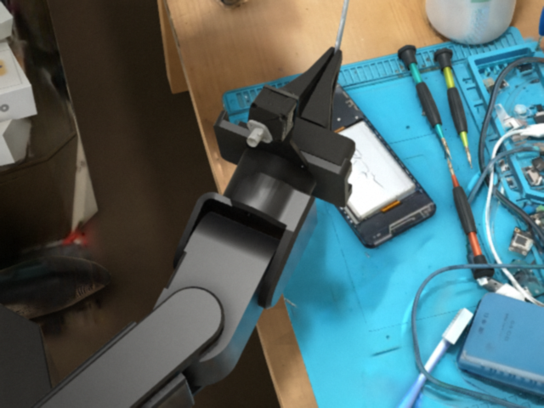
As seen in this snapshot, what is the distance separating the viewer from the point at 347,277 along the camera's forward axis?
1.049 metres

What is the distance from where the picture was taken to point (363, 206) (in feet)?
3.514

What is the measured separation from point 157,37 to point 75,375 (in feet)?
4.272

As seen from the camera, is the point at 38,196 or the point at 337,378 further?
the point at 38,196

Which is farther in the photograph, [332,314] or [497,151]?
[497,151]

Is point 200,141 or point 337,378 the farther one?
point 200,141

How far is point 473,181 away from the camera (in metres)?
1.094

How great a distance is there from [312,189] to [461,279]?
215 millimetres

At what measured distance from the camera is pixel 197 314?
821mm

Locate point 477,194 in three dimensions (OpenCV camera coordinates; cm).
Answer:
(17.9, -0.9, 108.8)

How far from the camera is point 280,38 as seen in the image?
1176mm

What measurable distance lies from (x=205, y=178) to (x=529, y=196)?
35.60 inches

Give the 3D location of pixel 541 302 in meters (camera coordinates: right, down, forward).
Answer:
(0.224, 0.082, 1.036)

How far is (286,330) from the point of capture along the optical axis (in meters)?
1.026

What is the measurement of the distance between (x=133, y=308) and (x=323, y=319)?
82.3 cm

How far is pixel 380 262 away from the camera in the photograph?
1055 mm

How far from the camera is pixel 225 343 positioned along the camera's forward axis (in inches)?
32.44
